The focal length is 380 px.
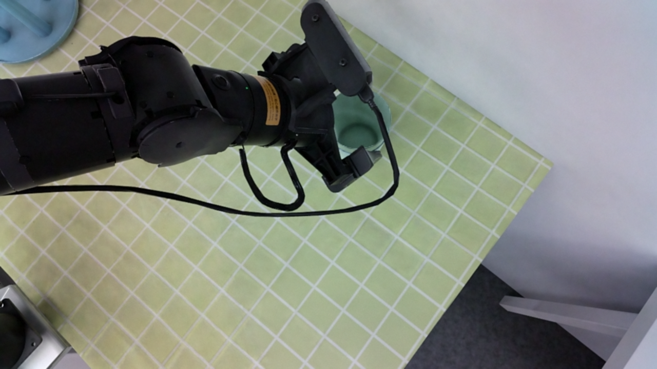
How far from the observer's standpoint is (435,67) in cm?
51.4

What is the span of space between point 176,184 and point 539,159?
1.645 ft

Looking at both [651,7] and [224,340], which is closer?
[651,7]

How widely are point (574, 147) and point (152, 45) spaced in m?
0.460

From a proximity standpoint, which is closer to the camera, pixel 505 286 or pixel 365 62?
pixel 365 62

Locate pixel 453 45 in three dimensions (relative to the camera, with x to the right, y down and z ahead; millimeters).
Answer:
(151, -167, 452)

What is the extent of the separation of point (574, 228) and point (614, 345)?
562 millimetres

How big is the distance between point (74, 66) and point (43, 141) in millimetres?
512

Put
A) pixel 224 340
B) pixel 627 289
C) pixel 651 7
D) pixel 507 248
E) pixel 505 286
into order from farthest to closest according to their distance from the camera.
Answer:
pixel 505 286 > pixel 507 248 > pixel 627 289 > pixel 224 340 > pixel 651 7

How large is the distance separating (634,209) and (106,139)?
56.6 centimetres

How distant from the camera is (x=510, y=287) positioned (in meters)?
1.170

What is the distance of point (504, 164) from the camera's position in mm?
508

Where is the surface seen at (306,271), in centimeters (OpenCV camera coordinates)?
(-2.9, 11.4, 49.4)

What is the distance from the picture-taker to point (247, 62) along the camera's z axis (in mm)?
573

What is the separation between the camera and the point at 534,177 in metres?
0.501

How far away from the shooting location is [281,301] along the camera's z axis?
0.487 m

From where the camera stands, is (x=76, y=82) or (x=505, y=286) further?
(x=505, y=286)

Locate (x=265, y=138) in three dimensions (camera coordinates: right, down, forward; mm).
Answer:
(-50, -36, 297)

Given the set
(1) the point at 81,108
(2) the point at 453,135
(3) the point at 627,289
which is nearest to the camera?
(1) the point at 81,108

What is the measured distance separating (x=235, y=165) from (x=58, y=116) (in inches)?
13.70

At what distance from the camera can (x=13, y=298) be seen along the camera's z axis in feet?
1.661

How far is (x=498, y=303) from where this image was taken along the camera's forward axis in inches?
45.76

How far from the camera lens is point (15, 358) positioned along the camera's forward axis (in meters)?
0.454
